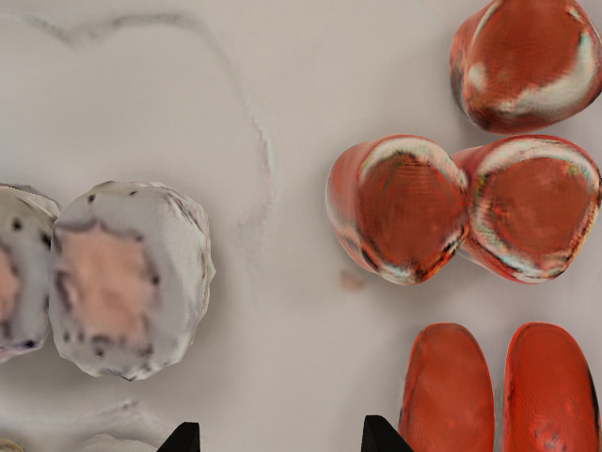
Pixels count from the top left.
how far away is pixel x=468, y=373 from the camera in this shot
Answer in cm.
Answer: 16.9 centimeters.
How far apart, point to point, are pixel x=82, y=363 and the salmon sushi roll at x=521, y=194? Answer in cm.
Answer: 10.8 centimeters.
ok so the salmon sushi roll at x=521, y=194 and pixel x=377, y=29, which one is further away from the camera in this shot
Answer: Pixel x=377, y=29.
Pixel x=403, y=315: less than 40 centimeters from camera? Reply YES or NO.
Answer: YES.
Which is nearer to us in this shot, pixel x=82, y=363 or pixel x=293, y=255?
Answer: Pixel x=82, y=363.
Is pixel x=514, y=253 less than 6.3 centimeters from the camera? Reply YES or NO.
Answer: NO.
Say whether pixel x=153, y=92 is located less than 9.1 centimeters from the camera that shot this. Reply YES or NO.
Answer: NO.
